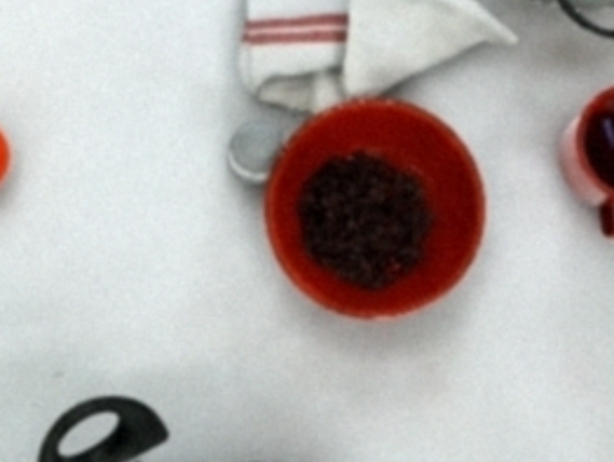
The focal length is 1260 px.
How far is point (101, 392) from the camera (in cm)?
92.2
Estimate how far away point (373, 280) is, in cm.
96.2
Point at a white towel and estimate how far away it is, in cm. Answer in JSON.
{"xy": [301, 52], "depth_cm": 96.1}
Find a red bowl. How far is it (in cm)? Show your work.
Position in the image: (446, 240)
Endpoints: (265, 208), (485, 208)
Size in the image = 485 - 265 = 220 px
Physical size ≈ 16.2 cm
Distance from the camera = focal length * physical size / size in the image = 1260 * 16.2 / 220 = 92.8 cm
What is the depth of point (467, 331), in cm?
98.4
